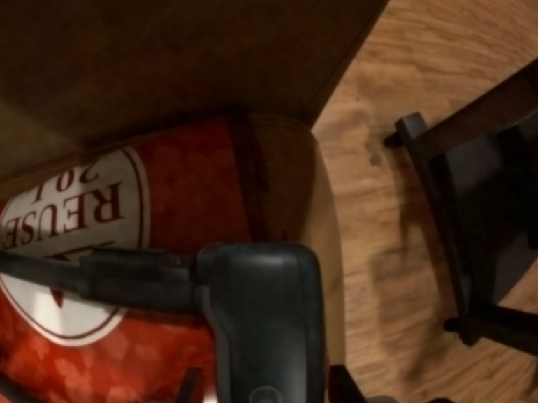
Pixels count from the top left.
Find the left/right offset of the spot at pixel (73, 391) relative to the tips of the gripper. I need it in centimetres.

12.3 centimetres left

Camera frame question: should the TCP go up or down to point at the spot at pixel (73, 391)?

Down

How far does the arm still need to advance before the fingertips are even with the spot at pixel (140, 340), in centimetres?

Approximately 1.7 centimetres

Do I correct left or right to get aligned with the spot at pixel (140, 340)?

Left

How far is the spot at pixel (61, 394) beyond where the jaws currently end, along the gripper axis, in centimetres?

Approximately 0.6 centimetres

The spot at pixel (140, 340): how far above or below the gripper axis, as the wrist camera sees it, in centimetres?

1.0 centimetres up

By how much, and which way, is the spot at pixel (61, 394) off to the side of the gripper, in centimetres?

13.7 centimetres left

